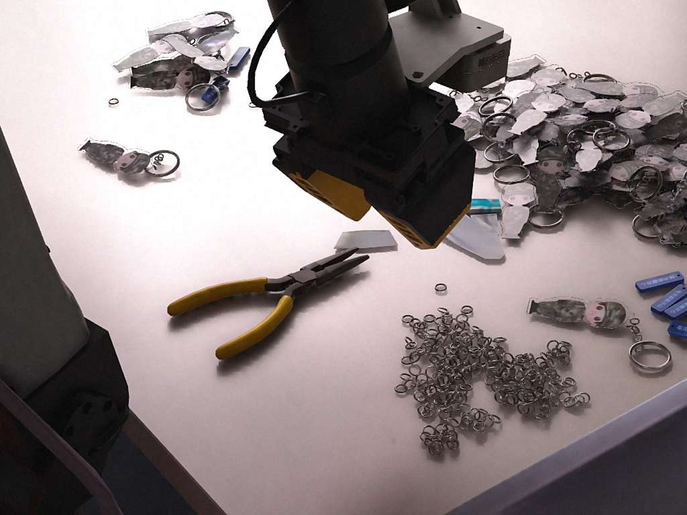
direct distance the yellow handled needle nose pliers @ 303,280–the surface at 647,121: 0.3 meters
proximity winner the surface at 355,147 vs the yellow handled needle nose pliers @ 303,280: the surface at 355,147
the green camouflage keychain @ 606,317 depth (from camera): 1.2 meters
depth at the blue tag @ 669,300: 1.2 meters
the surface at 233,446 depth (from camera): 1.1 meters
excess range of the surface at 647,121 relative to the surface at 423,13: 0.2 meters
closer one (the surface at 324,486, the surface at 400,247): the surface at 324,486
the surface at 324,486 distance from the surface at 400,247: 0.2 meters
